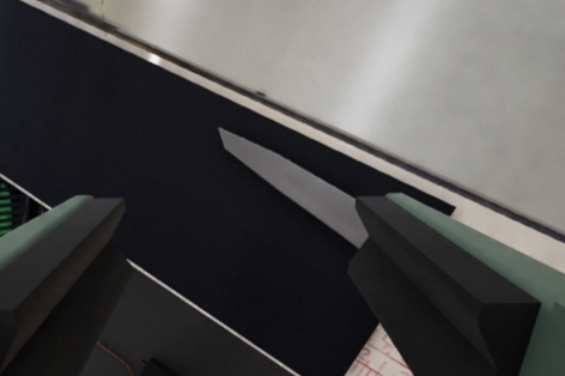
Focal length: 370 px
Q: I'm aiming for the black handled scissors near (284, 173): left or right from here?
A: Hmm, right.
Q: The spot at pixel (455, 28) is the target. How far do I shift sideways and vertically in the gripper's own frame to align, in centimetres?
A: The gripper should go 8.4cm to the right and 5.8cm up.
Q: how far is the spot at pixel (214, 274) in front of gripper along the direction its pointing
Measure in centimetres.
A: About 8.4cm.
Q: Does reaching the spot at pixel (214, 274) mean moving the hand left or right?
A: The answer is left.
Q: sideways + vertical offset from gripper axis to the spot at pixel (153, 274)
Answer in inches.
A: Aligning the claw with the spot at pixel (153, 274) in the gripper's frame takes 1.9in to the left and 2.6in down.
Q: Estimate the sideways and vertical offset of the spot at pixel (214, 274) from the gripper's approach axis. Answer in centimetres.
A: In the gripper's own frame, pointing the fingers straight at the spot at pixel (214, 274) calls for a shift of 1.2cm to the left and 5.8cm down.
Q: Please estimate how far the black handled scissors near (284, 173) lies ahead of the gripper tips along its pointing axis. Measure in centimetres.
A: I'd say 7.4cm.
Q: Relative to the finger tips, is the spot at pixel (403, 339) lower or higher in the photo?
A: In the photo, the spot at pixel (403, 339) appears lower than the finger tips.
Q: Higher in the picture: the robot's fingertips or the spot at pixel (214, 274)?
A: In the picture, the robot's fingertips appear higher than the spot at pixel (214, 274).
